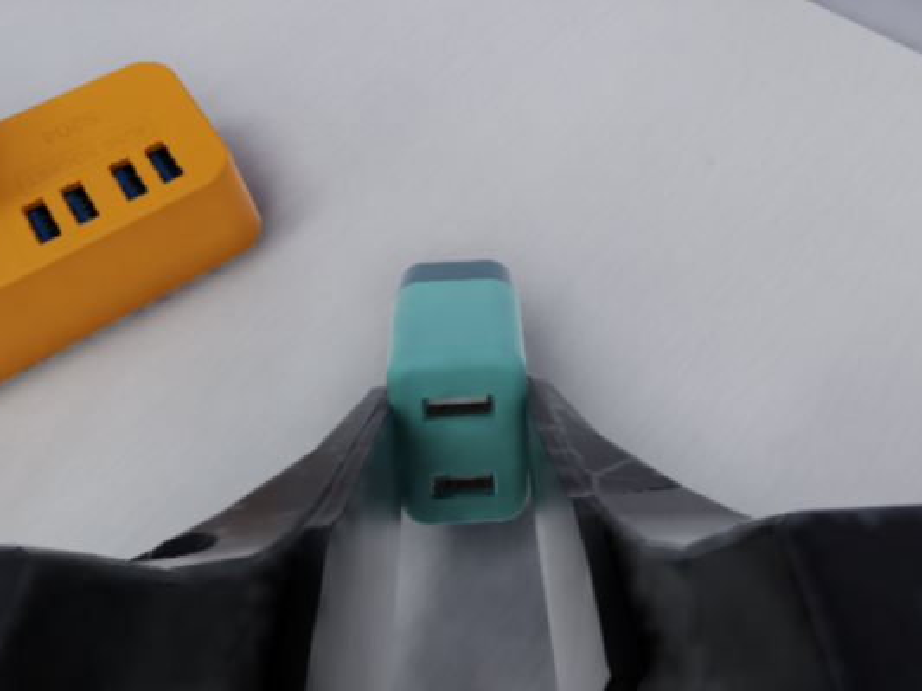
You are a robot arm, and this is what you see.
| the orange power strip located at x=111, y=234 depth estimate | 0.169 m |
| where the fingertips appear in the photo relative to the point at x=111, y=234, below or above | Below |
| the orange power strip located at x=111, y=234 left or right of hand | Left |
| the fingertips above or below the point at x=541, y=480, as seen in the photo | Above |
